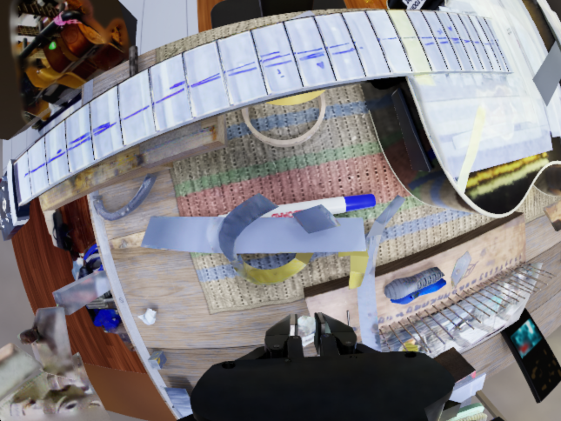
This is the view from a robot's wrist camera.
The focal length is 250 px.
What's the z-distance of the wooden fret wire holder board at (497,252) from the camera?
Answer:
21.4cm
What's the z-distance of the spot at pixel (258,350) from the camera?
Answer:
12.5cm
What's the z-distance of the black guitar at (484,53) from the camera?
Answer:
12.1cm
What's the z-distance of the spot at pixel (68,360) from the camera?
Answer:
10.2cm
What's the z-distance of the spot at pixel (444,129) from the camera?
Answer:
13.5cm
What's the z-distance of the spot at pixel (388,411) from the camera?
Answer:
4.7cm
